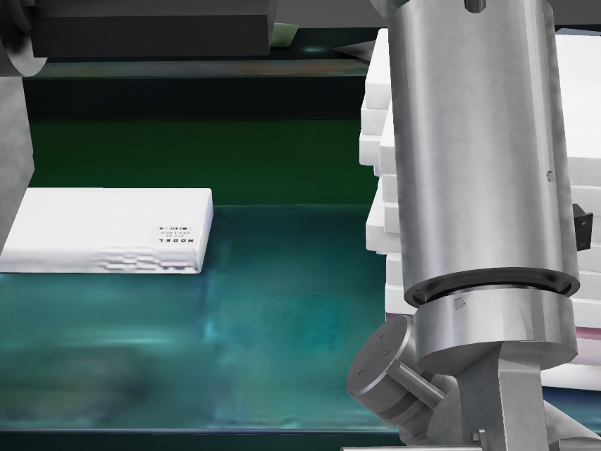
3D dist point (507, 115) to the pack near (134, 232) (metres) = 0.9
point (332, 322) depth from viewpoint (metres) = 1.3
distance camera to the pack near (134, 232) (metres) = 1.4
